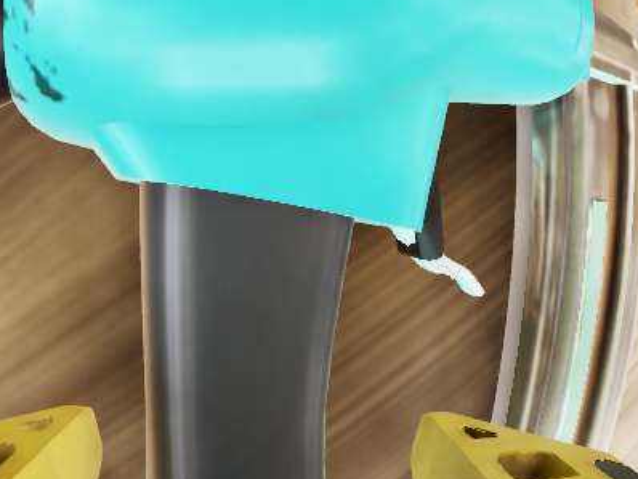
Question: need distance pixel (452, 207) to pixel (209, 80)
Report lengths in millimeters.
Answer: 106

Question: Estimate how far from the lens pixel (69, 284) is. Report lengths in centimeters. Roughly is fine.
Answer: 12

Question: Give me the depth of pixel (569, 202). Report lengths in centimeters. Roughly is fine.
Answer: 14

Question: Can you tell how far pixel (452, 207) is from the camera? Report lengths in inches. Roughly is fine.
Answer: 6

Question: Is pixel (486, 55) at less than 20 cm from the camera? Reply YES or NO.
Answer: YES

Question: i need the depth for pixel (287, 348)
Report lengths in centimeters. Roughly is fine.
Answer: 9

